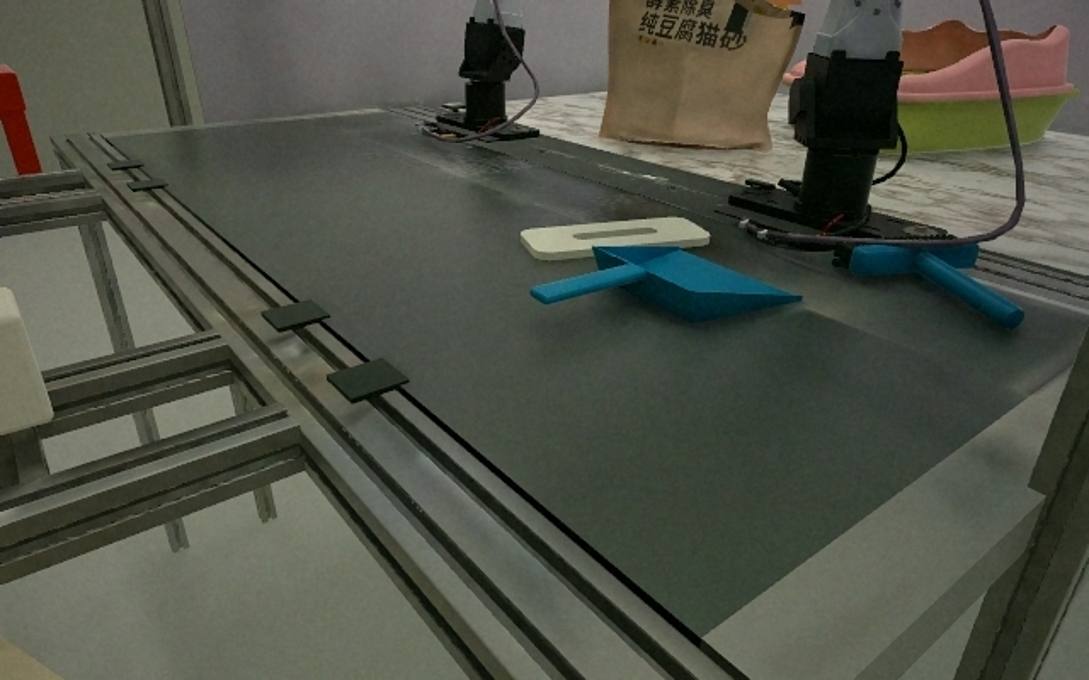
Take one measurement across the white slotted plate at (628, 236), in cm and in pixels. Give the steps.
Actual size ≈ 16.8 cm
Opposite edges: (524, 246), (704, 230)
Size in the image = √((704 − 524)² + (246 − 230)²) = 181 px
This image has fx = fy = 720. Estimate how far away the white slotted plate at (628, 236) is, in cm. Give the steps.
Distance from the camera = focal length × actual size / size in the image = 720 × 16.8 / 181 = 66.8 cm
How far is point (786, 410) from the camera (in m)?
0.39
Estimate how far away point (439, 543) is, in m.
0.31
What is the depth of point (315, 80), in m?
1.24
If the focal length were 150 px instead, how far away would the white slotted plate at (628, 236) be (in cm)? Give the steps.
Distance from the camera = focal length × actual size / size in the image = 150 × 16.8 / 181 = 13.9 cm
